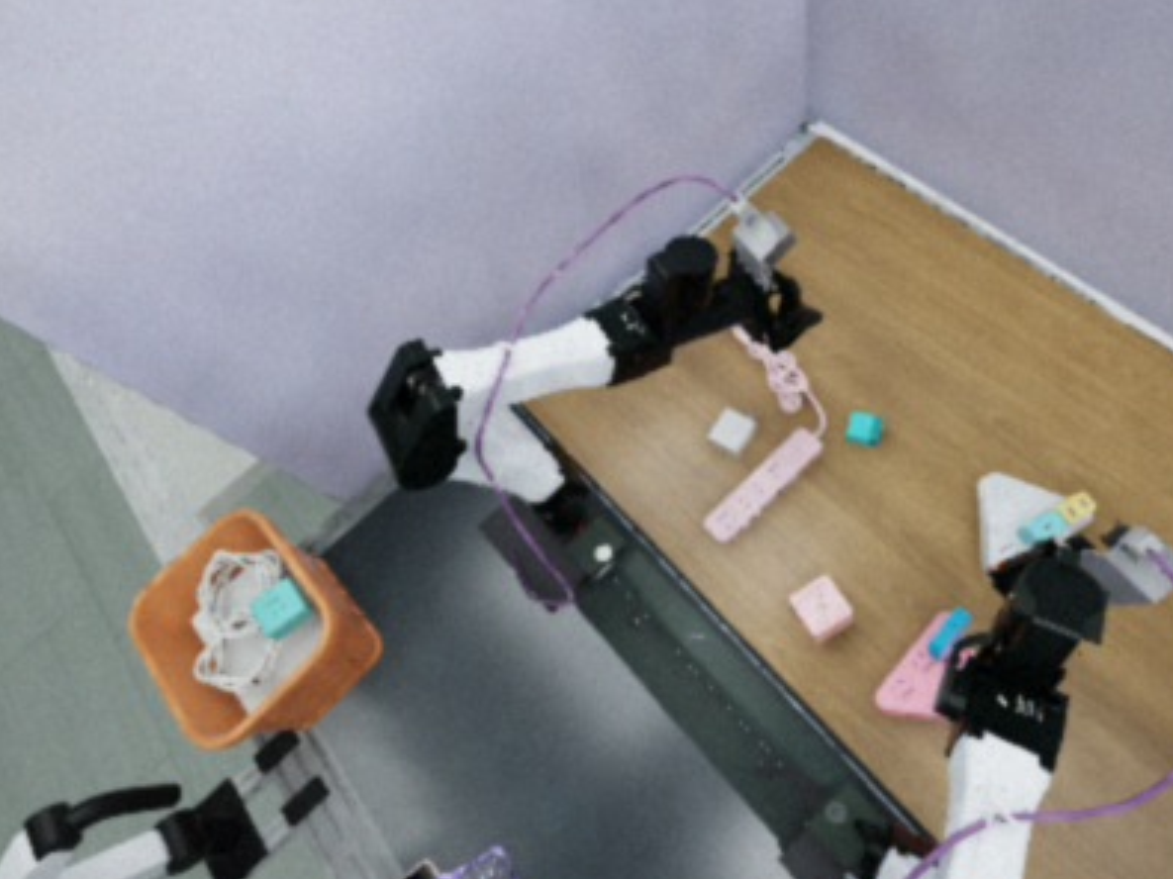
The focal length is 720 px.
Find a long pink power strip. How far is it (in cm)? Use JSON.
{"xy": [803, 440], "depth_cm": 103.9}
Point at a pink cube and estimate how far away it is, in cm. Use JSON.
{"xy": [835, 610], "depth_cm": 90.9}
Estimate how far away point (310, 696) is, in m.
0.987
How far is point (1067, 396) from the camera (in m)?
1.011
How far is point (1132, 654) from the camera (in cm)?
87.7
